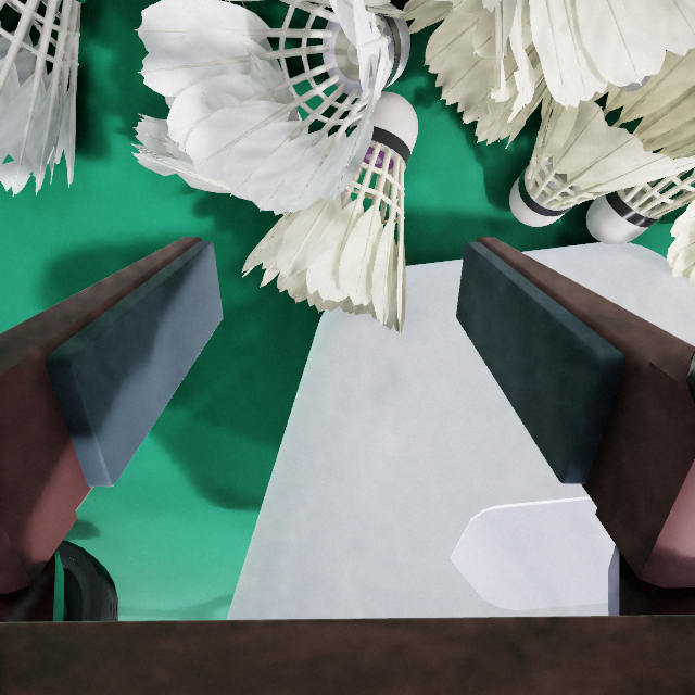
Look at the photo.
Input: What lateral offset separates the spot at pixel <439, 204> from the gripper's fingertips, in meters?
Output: 0.05 meters right.
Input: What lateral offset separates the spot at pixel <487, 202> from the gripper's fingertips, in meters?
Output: 0.07 meters right.
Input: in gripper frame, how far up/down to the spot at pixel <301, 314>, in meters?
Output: Shift 0.06 meters down.
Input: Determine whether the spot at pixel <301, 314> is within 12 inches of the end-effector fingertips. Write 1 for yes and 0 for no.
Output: 1
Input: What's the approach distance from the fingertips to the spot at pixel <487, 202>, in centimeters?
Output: Looks like 11 centimeters.
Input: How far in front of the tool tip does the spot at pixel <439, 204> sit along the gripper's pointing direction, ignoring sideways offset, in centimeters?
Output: 11 centimeters forward.
